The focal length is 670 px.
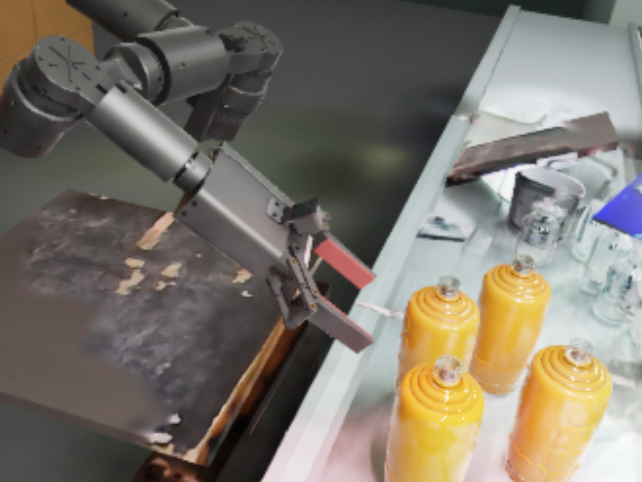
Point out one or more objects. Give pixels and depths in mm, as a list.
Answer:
- worn wooden stool (145, 336): 1184 mm
- amber bottle (428, 397): 635 mm
- clear bottle (619, 293): 1003 mm

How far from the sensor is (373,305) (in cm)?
100.3

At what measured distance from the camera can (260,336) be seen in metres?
1.21

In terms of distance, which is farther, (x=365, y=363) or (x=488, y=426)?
(x=365, y=363)

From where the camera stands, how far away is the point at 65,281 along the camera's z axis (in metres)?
1.29

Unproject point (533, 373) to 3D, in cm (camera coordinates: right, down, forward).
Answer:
(22.1, 13.7, 69.4)

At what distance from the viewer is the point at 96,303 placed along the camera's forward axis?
49.17 inches

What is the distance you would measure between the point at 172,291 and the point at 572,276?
73.3 cm

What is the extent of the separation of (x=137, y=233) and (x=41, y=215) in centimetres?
22.2

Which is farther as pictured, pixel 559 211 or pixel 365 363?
pixel 559 211

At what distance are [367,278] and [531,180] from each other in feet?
2.21

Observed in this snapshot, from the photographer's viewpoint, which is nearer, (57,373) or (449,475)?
(449,475)

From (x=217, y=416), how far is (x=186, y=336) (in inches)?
7.70

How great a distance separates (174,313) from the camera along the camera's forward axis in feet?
4.08

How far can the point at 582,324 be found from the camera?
1.02 metres

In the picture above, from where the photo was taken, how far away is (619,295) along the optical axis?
100.5 centimetres

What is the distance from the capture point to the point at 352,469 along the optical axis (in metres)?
0.76

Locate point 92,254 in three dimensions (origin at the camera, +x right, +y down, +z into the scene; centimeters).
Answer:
(-46.5, 2.7, 137.8)
